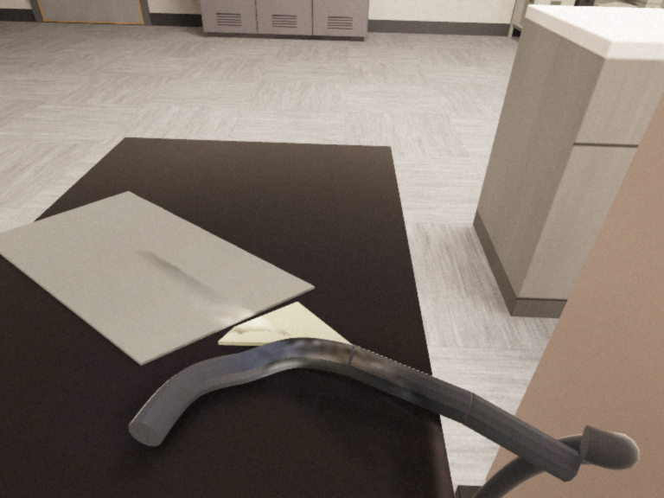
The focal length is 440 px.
Point (x=484, y=443) is how far from the camera?
Answer:
~77.7cm.
For this image, determine the depth of point (x=416, y=250).
Answer:
~124.1cm.
What distance separates point (x=416, y=270) from the camera?
Answer:
~116.8cm.
What depth would a depth sensor at the camera report for point (x=528, y=317)?
Answer:
~103.3cm.
Estimate depth: point (x=146, y=424).
Answer:
~13.5cm.
What's the camera depth reading for point (x=448, y=233)?
Answer:
~131.6cm.
distance camera point (x=459, y=207)
Answer:
~144.1cm.
Calculate the distance from point (x=416, y=250) to point (x=146, y=424).
Answer:
~114.6cm.
